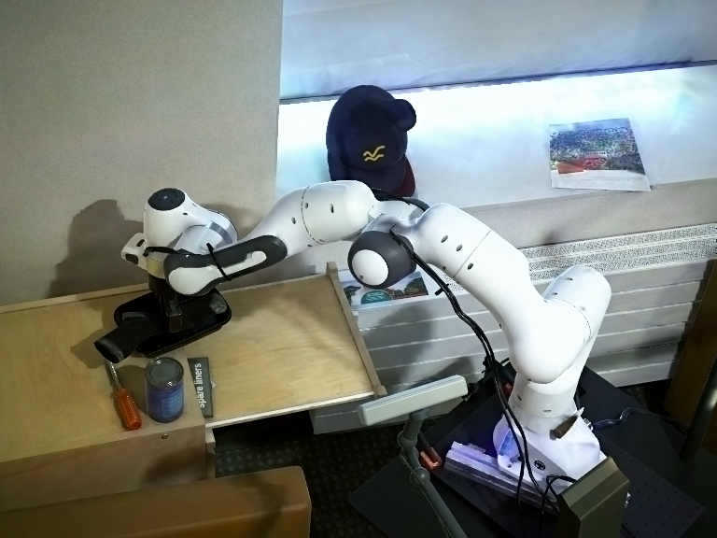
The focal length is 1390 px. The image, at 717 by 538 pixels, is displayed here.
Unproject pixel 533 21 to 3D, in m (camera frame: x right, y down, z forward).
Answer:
(0.414, -0.583, 3.282)

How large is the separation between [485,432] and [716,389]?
45.0cm

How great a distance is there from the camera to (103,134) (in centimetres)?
274.9

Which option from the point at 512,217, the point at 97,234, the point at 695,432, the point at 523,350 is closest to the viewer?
the point at 523,350

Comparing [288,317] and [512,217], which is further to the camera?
[512,217]

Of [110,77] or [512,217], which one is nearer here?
[110,77]

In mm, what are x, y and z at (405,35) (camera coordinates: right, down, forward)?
(109, -540, 3222)

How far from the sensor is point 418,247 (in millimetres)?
2391

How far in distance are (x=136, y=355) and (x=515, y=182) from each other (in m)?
0.972

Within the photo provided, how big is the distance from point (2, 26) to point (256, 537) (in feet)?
3.492

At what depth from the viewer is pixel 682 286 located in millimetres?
3355

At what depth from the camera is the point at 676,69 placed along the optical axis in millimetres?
3547

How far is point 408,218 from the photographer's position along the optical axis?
244.3 centimetres

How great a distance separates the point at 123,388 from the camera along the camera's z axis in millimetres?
2757

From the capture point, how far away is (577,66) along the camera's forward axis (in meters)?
3.416

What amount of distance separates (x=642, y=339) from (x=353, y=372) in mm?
936

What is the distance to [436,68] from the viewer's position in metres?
3.314
